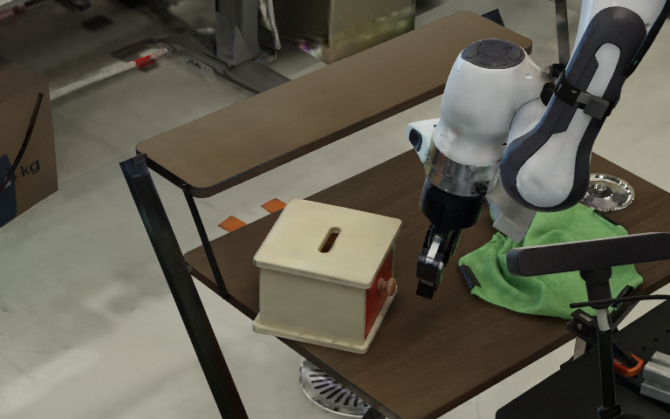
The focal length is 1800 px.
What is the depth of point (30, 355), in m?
3.356
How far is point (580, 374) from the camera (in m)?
2.136
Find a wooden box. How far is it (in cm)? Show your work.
Location: (311, 284)
Edges: (253, 260), (396, 290)
Apparent span = sqrt((396 - 253)**2 + (290 - 260)**2) = 146 px
True span ~ 18.6 cm
Distance from the camera = focal length * true span / apparent span = 1800 * 18.6 / 146 = 229.3 cm
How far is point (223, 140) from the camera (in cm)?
238.5
